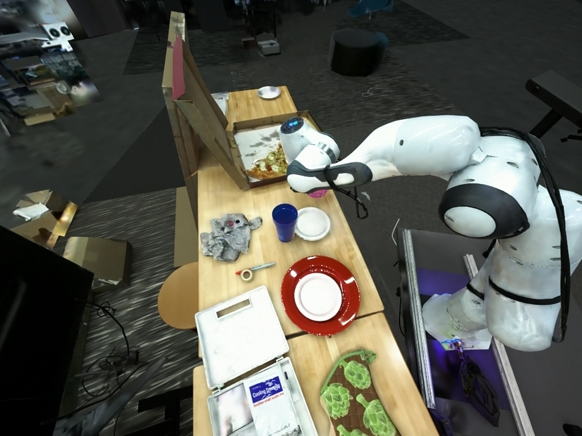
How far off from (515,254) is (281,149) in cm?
97.9

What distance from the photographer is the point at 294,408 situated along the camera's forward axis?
1.837 ft

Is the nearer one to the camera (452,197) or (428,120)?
(452,197)

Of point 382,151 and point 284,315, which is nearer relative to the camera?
point 382,151

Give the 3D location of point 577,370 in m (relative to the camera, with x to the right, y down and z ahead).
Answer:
(0.963, 0.514, 0.767)

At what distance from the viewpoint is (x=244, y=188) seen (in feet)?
3.34

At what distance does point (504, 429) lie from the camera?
0.68 m

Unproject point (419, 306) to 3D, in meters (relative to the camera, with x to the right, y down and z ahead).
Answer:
(0.466, 0.320, 0.828)

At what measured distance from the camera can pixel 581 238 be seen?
0.34 meters

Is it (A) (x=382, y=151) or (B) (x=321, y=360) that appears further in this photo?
(B) (x=321, y=360)

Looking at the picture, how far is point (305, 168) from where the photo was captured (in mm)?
585

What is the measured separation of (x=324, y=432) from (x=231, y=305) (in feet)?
1.34

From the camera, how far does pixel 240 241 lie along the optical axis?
856 mm

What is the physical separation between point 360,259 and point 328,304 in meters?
0.21

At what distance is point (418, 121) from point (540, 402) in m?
0.99

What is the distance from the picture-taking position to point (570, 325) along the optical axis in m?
0.85

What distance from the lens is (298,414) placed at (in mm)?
593
